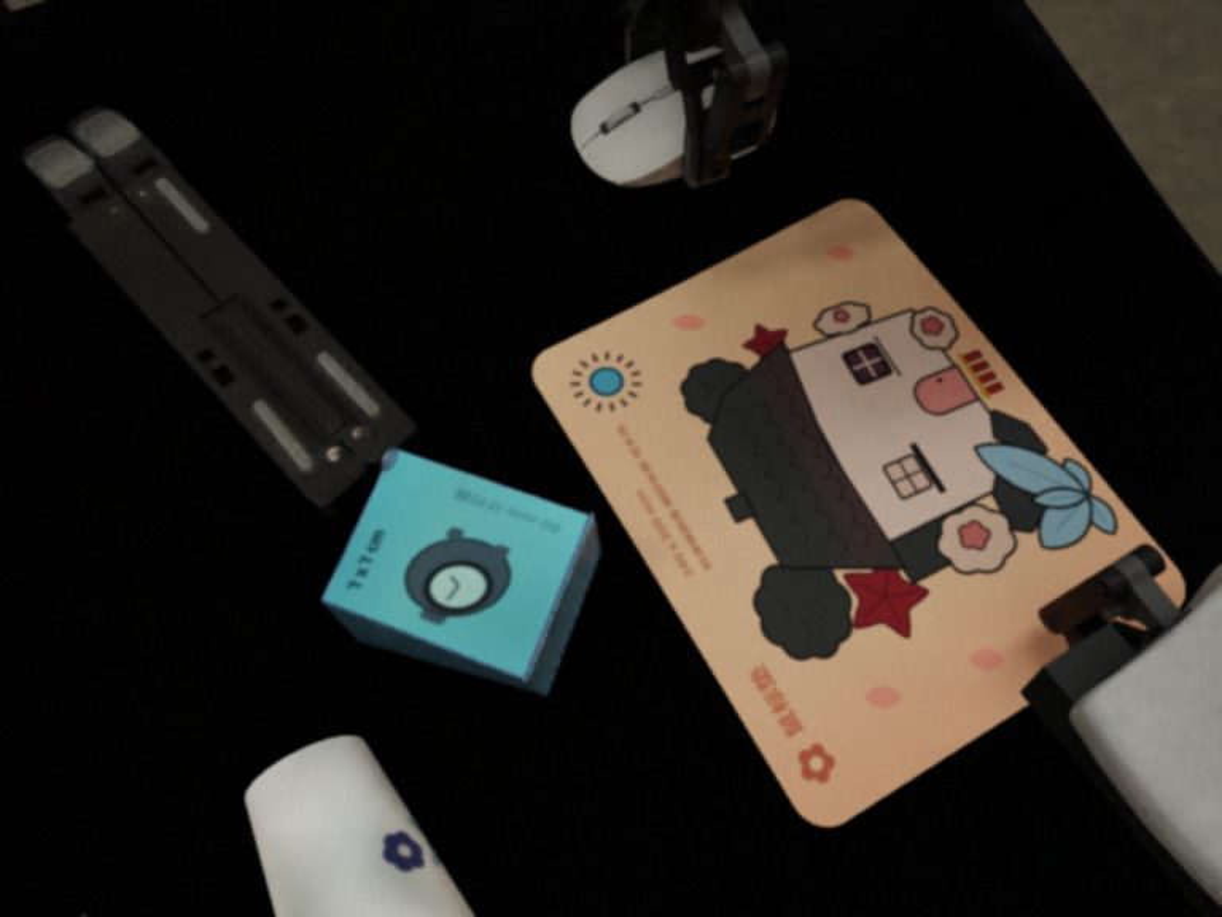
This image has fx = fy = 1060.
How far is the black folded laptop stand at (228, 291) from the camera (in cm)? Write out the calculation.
Physical size ≈ 6.2 cm
Opposite edges: (170, 343), (262, 262)
Size in the image = √((262 − 170)² + (343 − 262)²) = 123 px
Depth = focal length × physical size ÷ size in the image = 1060 × 6.2 ÷ 123 = 53.4 cm
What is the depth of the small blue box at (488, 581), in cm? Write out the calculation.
Physical size ≈ 10.3 cm
Opposite edges: (351, 536), (579, 611)
Size in the image = √((579 − 351)² + (611 − 536)²) = 240 px
Depth = focal length × physical size ÷ size in the image = 1060 × 10.3 ÷ 240 = 45.5 cm
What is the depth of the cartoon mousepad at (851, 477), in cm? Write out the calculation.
Physical size ≈ 25.9 cm
Opposite edges: (716, 264), (1005, 719)
Size in the image = √((1005 − 716)² + (719 − 264)²) = 539 px
Depth = focal length × physical size ÷ size in the image = 1060 × 25.9 ÷ 539 = 50.9 cm
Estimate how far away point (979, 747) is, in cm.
45.2
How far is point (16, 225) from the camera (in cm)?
57.1
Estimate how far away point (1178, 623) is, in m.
0.280
